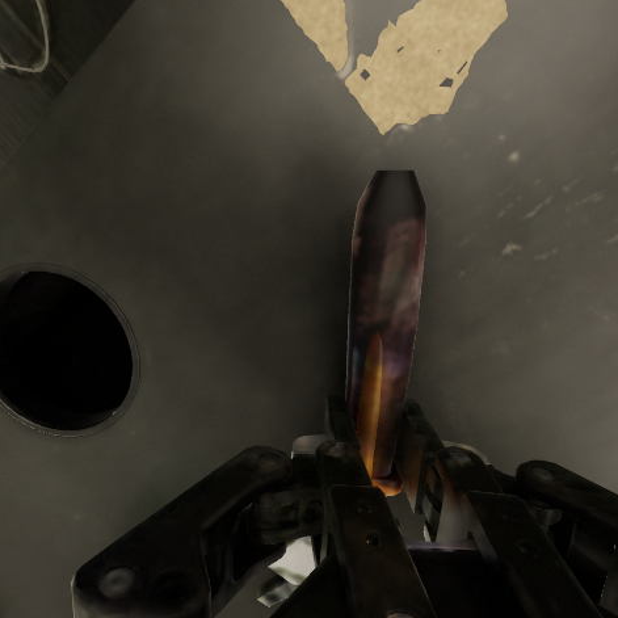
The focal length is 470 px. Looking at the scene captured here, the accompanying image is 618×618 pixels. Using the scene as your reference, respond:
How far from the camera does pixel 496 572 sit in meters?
0.083

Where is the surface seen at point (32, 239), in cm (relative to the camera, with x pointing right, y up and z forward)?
(-11.1, 2.8, 18.0)

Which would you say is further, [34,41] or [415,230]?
[34,41]

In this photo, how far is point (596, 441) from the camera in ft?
0.612

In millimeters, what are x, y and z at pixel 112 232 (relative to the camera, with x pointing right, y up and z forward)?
(-77, 29, 178)

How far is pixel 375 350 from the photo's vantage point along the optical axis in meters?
0.148

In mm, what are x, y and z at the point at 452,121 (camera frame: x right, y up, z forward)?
(46, 61, 162)

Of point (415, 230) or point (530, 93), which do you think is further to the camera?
point (530, 93)

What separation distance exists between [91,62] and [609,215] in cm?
18.5

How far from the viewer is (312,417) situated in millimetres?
192

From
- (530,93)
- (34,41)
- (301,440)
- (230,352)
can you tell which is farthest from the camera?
(34,41)

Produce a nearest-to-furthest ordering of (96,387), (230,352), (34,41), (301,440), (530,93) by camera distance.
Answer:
(301,440) → (530,93) → (230,352) → (96,387) → (34,41)

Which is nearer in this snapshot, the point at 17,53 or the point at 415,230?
the point at 415,230

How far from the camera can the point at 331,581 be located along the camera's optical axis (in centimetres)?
8.2

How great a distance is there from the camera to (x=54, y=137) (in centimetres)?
17.0

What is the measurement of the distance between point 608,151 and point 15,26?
1045 mm

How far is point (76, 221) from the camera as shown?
17.7cm

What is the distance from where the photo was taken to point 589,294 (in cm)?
17.3

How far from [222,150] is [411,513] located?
16.6cm

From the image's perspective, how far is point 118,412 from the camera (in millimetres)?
197

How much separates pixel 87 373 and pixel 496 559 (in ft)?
1.041

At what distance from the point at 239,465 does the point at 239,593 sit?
14.7cm

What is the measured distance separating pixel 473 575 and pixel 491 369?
0.348ft
